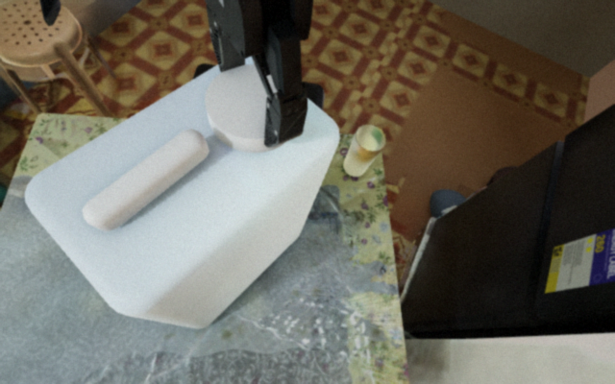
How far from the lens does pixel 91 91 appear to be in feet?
4.47

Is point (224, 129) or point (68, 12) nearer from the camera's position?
point (224, 129)

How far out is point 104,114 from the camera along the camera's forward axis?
1481 millimetres

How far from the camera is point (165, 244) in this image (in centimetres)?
28.9

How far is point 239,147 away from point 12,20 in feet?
4.64

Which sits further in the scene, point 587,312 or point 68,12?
point 68,12

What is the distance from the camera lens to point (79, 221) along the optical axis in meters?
0.29

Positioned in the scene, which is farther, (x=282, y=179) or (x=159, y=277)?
(x=282, y=179)

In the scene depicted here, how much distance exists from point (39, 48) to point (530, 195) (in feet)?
5.37

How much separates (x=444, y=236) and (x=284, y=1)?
1266 mm

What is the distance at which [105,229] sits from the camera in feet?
0.92

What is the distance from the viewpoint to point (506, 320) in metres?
0.75

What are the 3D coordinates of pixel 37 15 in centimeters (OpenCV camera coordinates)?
(-98.4, -64.3, 119.8)

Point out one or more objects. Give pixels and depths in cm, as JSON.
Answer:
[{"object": "pale yellow cup", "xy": [372, 146], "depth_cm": 74.6}, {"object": "white jug", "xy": [114, 196], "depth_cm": 27.3}, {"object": "beige stool", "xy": [23, 20], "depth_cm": 118.1}]

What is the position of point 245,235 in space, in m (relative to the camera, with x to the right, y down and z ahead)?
(-0.064, 0.045, 0.338)

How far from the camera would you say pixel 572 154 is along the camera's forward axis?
812 mm

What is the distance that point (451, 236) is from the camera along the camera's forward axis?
1.25m

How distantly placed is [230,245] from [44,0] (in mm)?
543
